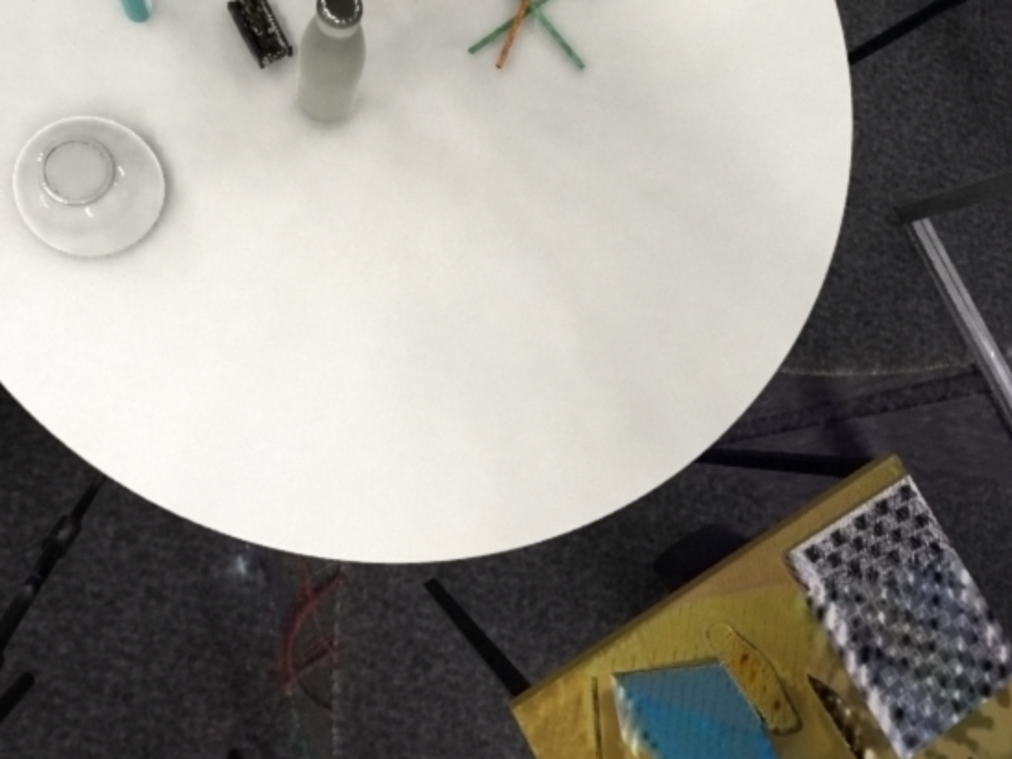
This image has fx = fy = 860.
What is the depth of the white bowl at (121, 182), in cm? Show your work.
Actual span ≈ 14.4 cm
Edges: (38, 235), (136, 137)
Span in pixels = √((136 − 38)² + (235 − 137)²) = 139 px
Distance = focal length × actual span / span in pixels = 860 × 14.4 / 139 = 89.1 cm
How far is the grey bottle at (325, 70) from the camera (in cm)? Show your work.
Actual span ≈ 6.6 cm
Edges: (297, 65), (360, 78)
Span in pixels = √((360 − 297)² + (78 − 65)²) = 64 px
Distance = focal length × actual span / span in pixels = 860 × 6.6 / 64 = 88.7 cm
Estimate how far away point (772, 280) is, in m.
1.126
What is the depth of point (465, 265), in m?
1.042
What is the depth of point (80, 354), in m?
0.937
